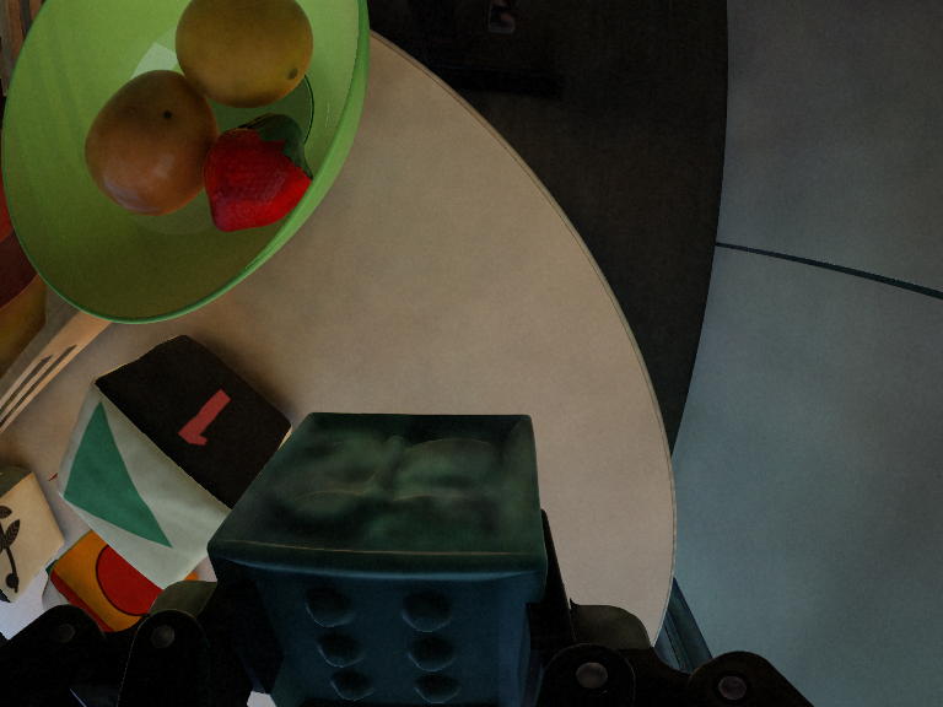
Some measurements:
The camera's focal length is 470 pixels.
Prompt: How far are the pincers' tips from the orange-brown fruit @ (127, 140) (m)? Leave out the unit.
Response: 0.159

Prompt: How far are the pincers' tips from the round fruit @ (254, 33) (m)? Leave out the unit.
Response: 0.164

Prompt: How far are the pincers' tips from the red strawberry toy @ (241, 165) (m)? Leave out the unit.
Response: 0.132

